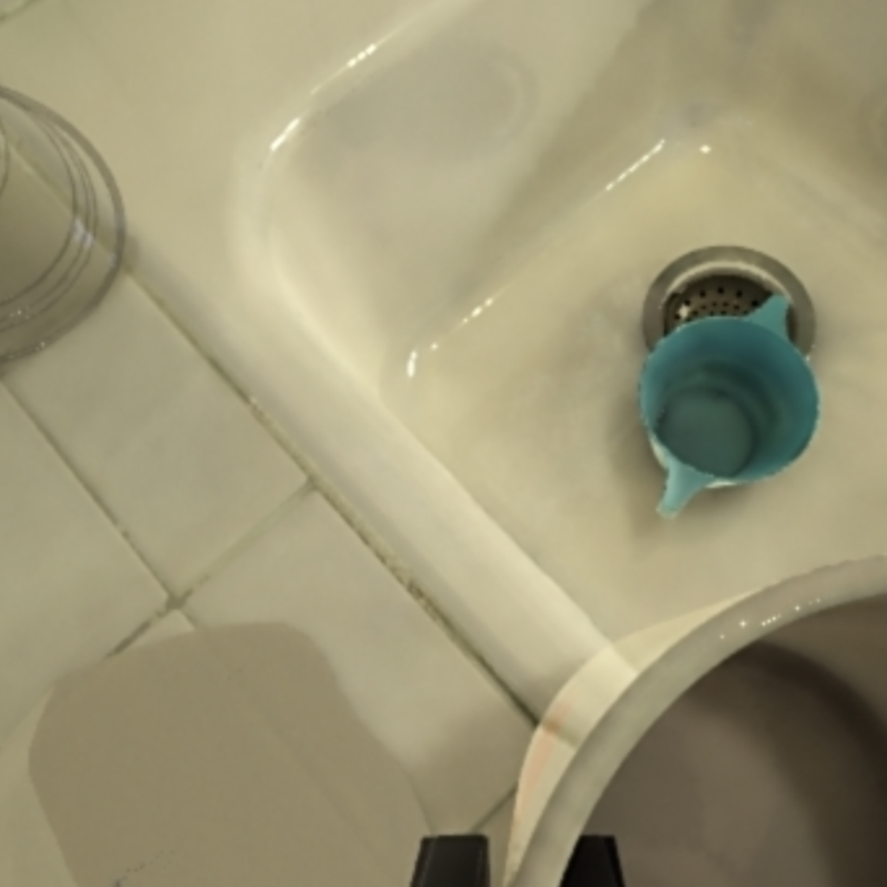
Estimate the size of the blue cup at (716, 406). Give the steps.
True size ~ 10.2 cm
Opposite edges: (648, 431), (811, 372)
Size in pixels = sqrt((811 - 648)**2 + (431 - 372)**2) = 173 px
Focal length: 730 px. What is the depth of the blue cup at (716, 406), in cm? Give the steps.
Depth = focal length * true size / size in pixels = 730 * 10.2 / 173 = 43.0 cm
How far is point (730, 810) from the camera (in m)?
0.144
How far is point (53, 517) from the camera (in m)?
0.234
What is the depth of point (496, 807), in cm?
20.6
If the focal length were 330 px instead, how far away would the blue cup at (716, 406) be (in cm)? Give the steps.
Depth = focal length * true size / size in pixels = 330 * 10.2 / 173 = 19.5 cm
